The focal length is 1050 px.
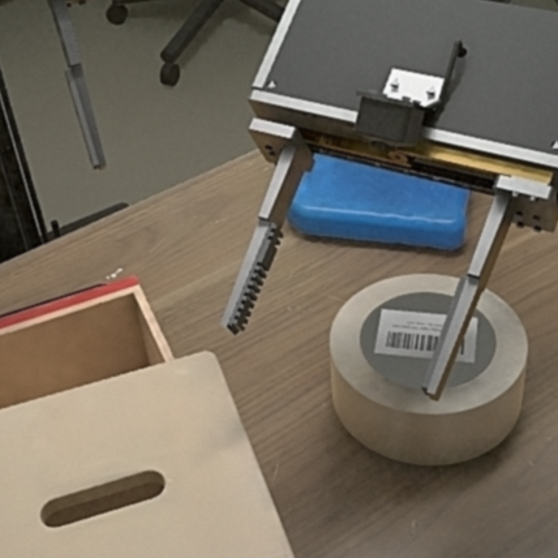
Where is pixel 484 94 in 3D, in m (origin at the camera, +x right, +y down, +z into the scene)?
(0.094, -0.084, 0.480)

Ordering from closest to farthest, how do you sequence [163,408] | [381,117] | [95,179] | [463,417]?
[381,117]
[163,408]
[463,417]
[95,179]

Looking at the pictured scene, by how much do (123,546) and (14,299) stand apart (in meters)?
0.331

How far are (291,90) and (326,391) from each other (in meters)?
0.240

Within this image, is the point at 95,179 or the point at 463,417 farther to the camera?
the point at 95,179

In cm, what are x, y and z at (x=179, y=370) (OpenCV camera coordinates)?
(-5.3, 4.8, 55.4)

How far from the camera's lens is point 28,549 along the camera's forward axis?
48.1 cm

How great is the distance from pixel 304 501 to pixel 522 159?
0.259 metres

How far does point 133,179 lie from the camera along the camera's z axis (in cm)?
229.9

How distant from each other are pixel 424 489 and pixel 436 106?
249 millimetres

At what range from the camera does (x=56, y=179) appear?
2319 millimetres

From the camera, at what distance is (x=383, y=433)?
0.627 m

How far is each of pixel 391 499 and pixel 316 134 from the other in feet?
0.754

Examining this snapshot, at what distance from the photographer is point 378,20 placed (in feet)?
1.673

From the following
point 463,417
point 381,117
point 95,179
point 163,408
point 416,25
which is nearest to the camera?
point 381,117

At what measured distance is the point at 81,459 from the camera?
51.6 centimetres

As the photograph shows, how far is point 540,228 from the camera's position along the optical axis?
1.606 feet

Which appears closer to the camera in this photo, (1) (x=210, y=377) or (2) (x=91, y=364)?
(1) (x=210, y=377)

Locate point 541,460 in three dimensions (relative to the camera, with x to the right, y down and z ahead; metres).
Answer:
(0.156, 0.108, 0.633)

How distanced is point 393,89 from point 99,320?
23.8 centimetres

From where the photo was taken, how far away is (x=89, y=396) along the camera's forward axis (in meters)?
0.545

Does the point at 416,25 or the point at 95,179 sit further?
the point at 95,179

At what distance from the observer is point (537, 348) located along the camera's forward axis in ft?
2.289
